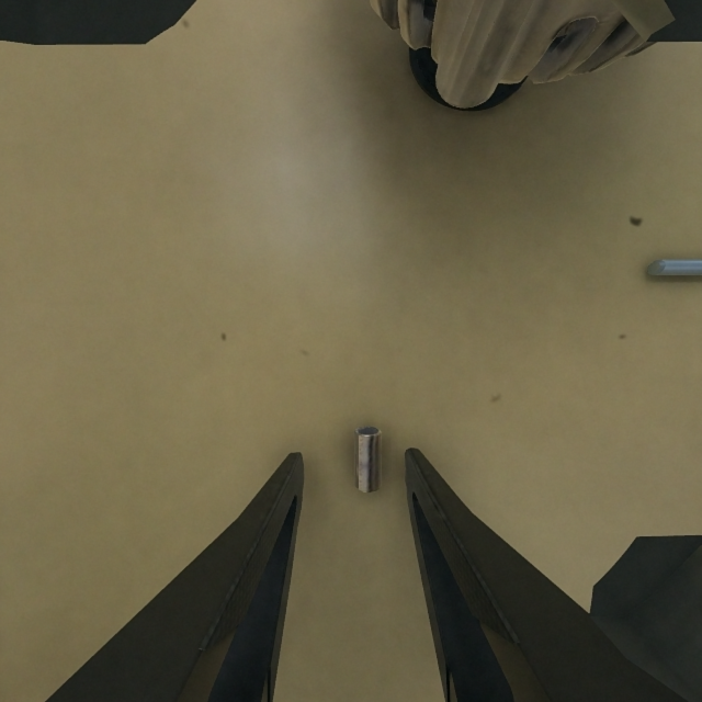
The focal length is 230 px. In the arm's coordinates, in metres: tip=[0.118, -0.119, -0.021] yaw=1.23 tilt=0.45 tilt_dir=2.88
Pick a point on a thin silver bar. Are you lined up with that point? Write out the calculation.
Thin silver bar: at (688, 264)
Where the gripper would land: (354, 451)
Error right in the image ≈ 0.146 m
Error up in the image ≈ 0.080 m
Image right, in the arm's axes = (cos(yaw), sin(yaw)) = (cos(1.23), sin(1.23)) = (0.334, 0.942)
Image up, in the arm's axes = (-sin(yaw), cos(yaw)) = (-0.942, 0.334)
Move = error right × image right + error up × image up = 0.146 × (0.334, 0.942) + 0.080 × (-0.942, 0.334) = (-0.027, 0.164) m
New position = tip + move = (0.118, -0.119) + (-0.027, 0.164) = (0.091, 0.045) m
Length of the move = √((-0.027)² + 0.164²) = 0.166 m
Lined up (within 0.02 m)? 0.166 ≥ 0.02, so no
